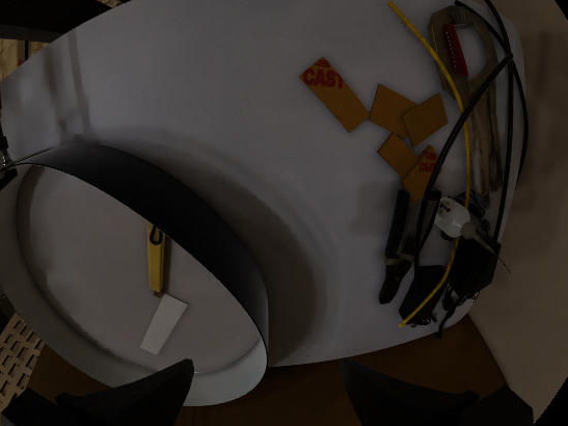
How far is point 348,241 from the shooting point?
29.5 cm

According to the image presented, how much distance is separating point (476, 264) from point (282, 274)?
29.0 centimetres

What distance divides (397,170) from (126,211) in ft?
1.06

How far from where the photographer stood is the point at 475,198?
279 millimetres

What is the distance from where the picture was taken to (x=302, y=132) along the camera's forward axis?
0.766 feet

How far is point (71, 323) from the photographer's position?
1.179ft

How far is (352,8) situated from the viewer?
0.582 feet

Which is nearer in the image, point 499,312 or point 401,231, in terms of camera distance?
point 401,231

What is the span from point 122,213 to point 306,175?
0.748ft

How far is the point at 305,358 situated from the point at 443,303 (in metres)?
0.28

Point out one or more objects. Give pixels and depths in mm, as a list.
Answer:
- large round shallow container (64, 240): 265 mm
- red handled bar clamp (8, 177): 143 mm
- long black cable (512, 101): 200 mm
- flat rectangular block (339, 98): 217 mm
- yellow tube (435, 58): 182 mm

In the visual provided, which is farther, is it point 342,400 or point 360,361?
point 360,361

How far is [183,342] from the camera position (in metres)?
0.37

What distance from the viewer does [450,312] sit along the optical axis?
37.7 cm

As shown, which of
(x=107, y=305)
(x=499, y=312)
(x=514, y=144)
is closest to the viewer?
(x=514, y=144)

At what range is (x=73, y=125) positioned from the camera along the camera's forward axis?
0.657ft

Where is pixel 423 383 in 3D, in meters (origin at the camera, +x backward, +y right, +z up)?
(-0.360, 0.295, -0.357)

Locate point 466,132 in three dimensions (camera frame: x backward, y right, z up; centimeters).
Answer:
(-22.6, 22.6, 9.3)
